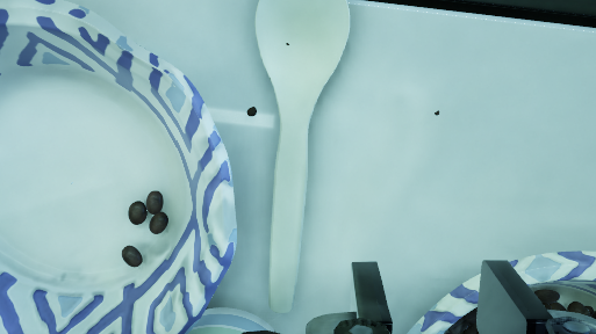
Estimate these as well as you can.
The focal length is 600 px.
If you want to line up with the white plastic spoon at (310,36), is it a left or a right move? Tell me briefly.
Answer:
The answer is left.
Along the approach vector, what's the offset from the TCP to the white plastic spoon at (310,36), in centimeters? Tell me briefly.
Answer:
10.1 cm from the fingertips.
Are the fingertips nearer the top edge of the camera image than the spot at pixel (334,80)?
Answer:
No.
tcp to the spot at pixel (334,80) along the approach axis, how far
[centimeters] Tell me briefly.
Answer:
10.3 cm.
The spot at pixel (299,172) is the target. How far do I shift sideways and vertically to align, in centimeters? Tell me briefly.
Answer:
Go 3.7 cm to the left and 1.3 cm up.
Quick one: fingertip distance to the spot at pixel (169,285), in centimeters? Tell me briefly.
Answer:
I'd put it at 12.6 cm.
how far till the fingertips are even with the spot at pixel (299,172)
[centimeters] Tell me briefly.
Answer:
9.6 cm ahead.
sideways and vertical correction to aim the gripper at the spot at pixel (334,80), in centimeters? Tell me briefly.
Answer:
Slide 2.2 cm to the left and 5.0 cm up.
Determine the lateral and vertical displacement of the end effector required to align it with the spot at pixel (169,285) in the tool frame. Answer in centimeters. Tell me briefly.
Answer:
You'd move 9.2 cm to the left and 3.3 cm down.
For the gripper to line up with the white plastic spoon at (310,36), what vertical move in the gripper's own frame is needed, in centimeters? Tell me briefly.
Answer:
Moving 6.8 cm up aligns it.
